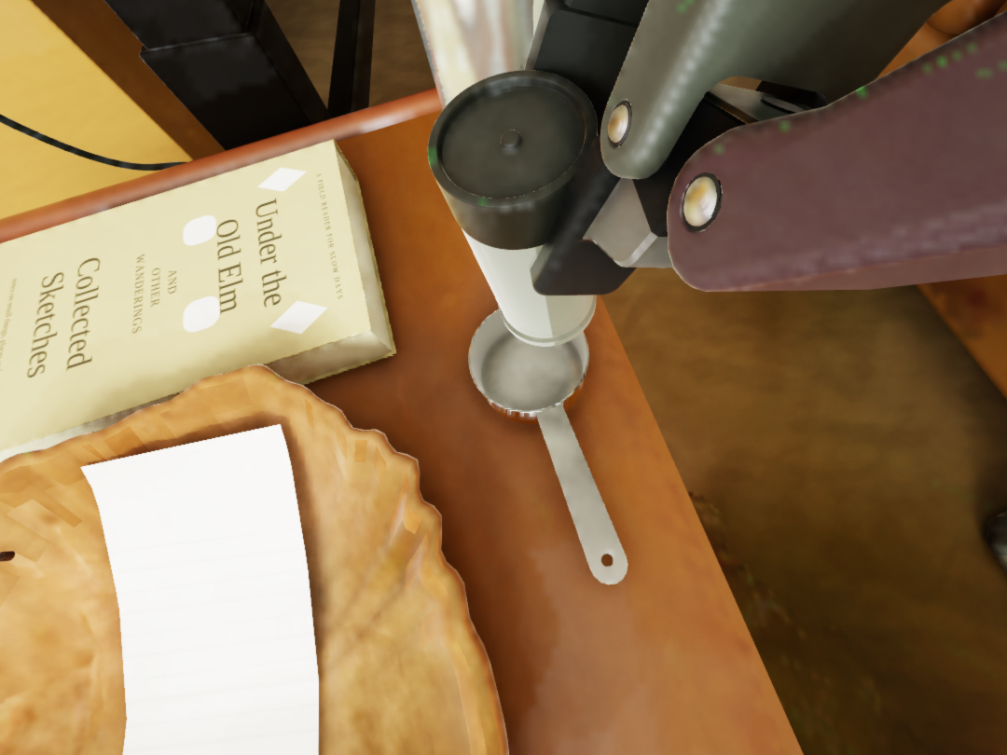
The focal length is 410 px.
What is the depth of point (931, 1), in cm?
4.1
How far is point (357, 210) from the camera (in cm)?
25.0
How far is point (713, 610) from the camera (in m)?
0.168
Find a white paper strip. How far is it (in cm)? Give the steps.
Position in the image: (236, 700)
Opposite edges: (121, 634), (312, 615)
Size in pixels = sqrt((312 - 121)^2 + (634 - 615)^2) = 192 px
Physical size ≈ 7.8 cm
Distance = focal length * physical size / size in pixels = 410 * 7.8 / 192 = 16.7 cm
